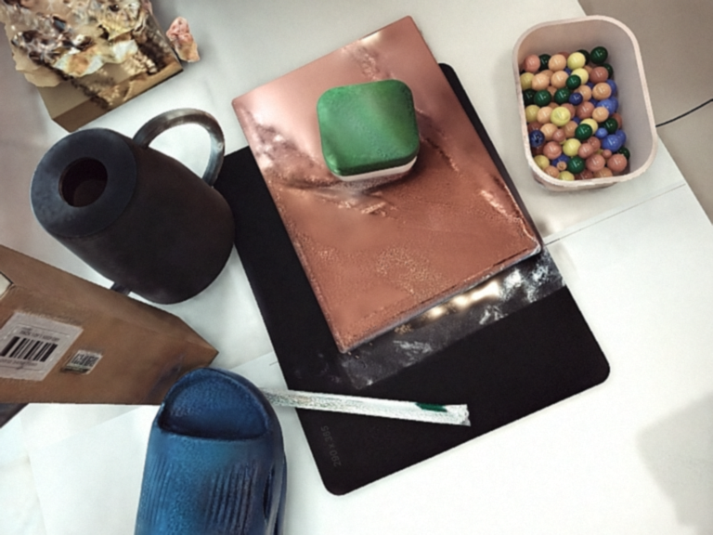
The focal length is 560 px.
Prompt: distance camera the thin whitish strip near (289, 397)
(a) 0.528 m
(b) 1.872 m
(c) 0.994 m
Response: a

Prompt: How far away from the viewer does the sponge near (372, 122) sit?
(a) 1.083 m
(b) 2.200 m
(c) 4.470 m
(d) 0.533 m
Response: d

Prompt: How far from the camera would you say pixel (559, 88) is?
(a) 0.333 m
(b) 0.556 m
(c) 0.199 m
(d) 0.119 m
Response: b

